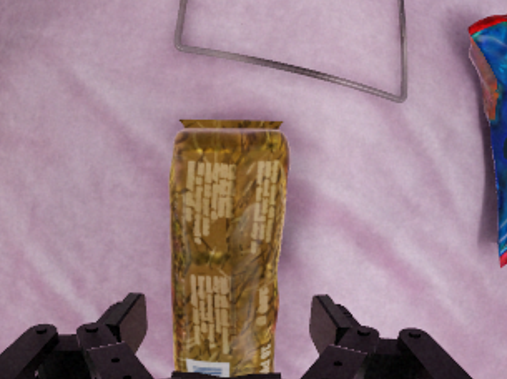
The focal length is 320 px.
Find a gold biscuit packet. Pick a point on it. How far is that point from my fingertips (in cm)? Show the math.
Where the fingertips would meet: at (228, 311), depth ~ 14.7 cm
Gold biscuit packet: at (216, 180), depth ~ 13.2 cm
Forward = object depth - fingertip depth = 13.2 - 14.7 = -1.5 cm
Right of the fingertips ~ -0.6 cm
Down from the fingertips ~ -6.2 cm
Distance = sqrt(forward**2 + right**2 + down**2) = sqrt((-1.5)**2 + (-0.6)**2 + (-6.2)**2) = 6.4 cm
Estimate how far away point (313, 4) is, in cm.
16.7
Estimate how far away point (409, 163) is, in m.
0.17
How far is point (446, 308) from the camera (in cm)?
18.4
